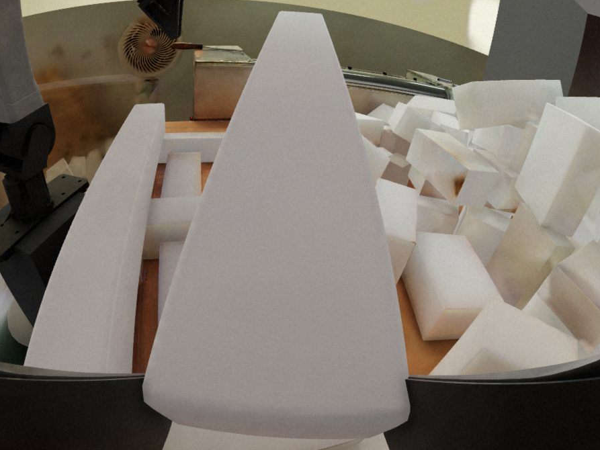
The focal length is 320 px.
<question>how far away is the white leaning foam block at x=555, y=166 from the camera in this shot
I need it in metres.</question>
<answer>0.239</answer>
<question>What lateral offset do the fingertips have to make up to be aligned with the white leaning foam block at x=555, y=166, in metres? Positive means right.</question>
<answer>+0.283</answer>
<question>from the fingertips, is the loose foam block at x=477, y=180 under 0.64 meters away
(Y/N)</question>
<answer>Y</answer>
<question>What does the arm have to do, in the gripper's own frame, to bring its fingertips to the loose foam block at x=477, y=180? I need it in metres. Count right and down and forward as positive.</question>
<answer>(+0.241, -0.016, +0.267)</answer>
